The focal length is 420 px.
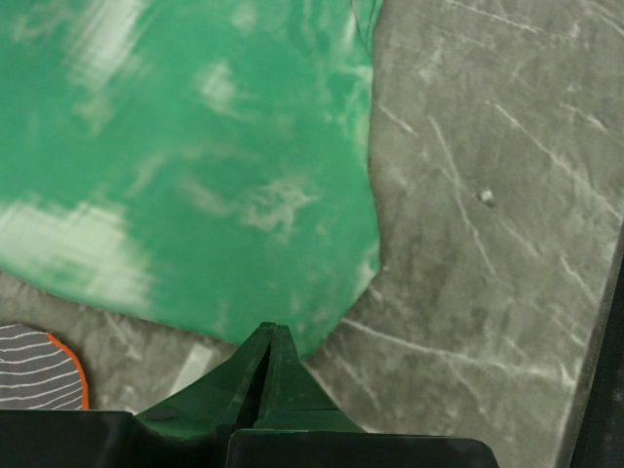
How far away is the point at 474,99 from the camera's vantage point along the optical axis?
0.793 feet

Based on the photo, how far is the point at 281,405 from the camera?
0.079 meters

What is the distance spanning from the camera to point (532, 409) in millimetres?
200

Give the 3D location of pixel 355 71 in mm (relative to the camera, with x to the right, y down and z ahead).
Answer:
(24, -91, 234)

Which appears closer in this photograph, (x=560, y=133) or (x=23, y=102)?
(x=23, y=102)

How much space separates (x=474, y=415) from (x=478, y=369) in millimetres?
22

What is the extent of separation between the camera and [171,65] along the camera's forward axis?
0.748 ft

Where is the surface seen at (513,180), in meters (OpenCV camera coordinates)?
(0.111, -0.029, 0.230)

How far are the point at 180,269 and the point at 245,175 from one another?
57 millimetres

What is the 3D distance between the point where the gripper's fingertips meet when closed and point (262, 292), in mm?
61

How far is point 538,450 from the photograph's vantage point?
0.196 m

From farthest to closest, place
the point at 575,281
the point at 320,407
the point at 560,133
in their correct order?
1. the point at 560,133
2. the point at 575,281
3. the point at 320,407

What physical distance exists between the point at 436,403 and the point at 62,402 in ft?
0.563

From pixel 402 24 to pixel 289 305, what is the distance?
182 mm

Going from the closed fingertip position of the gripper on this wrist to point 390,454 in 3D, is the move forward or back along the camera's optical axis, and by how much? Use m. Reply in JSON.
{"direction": "back", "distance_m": 0.109}

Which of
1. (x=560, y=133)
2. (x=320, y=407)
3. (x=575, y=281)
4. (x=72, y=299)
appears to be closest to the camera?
(x=320, y=407)

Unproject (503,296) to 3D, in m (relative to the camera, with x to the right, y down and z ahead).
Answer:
(0.098, 0.032, 0.213)

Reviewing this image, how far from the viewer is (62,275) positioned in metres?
0.197

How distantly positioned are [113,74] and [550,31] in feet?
0.852

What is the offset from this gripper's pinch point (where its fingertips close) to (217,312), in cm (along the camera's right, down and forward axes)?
(-3.2, 0.7, 5.6)

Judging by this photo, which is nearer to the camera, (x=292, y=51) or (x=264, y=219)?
(x=264, y=219)

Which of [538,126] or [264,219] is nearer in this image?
[264,219]

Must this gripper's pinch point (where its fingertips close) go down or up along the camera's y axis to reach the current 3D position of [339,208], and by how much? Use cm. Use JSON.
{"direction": "up", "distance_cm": 4.4}

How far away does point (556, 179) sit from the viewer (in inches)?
9.11

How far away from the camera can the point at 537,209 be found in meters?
0.226

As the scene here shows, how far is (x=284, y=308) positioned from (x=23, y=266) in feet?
0.410

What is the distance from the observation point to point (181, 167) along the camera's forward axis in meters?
0.214
